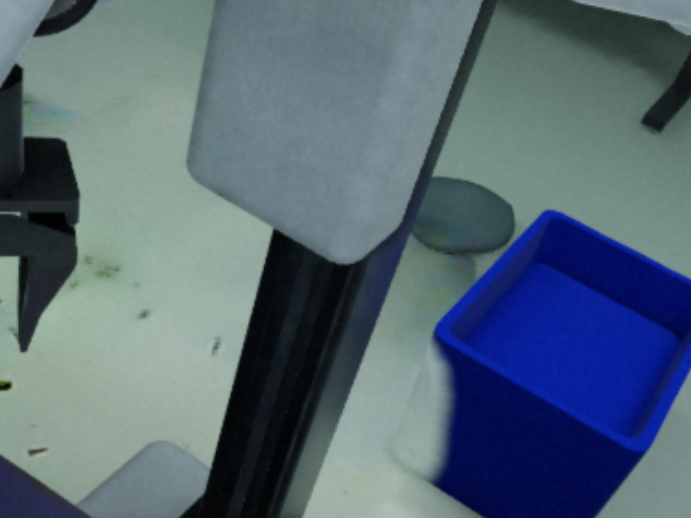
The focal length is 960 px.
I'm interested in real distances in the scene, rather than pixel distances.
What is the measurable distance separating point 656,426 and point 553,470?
0.18m

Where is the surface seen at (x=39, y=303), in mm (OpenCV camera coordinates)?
(-146, 21, 449)

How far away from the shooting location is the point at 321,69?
0.66 meters

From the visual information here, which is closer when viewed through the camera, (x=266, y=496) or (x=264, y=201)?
(x=264, y=201)

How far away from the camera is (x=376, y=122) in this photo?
2.157 feet

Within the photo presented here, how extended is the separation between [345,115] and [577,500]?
44.17 inches

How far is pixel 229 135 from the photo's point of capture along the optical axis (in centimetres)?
72.5

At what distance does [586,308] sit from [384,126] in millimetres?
1360

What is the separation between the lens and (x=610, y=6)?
32.1 cm

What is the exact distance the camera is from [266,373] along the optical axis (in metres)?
1.00

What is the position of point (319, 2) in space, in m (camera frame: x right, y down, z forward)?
(-0.017, -0.166, 0.641)

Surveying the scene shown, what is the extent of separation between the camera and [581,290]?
1.98 meters

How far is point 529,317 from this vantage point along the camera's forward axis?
1.86 meters

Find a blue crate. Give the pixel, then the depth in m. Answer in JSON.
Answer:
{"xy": [492, 376], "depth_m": 1.575}

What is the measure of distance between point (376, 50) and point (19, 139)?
283 millimetres

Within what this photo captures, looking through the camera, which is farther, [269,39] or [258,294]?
[258,294]

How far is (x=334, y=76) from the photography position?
25.92 inches
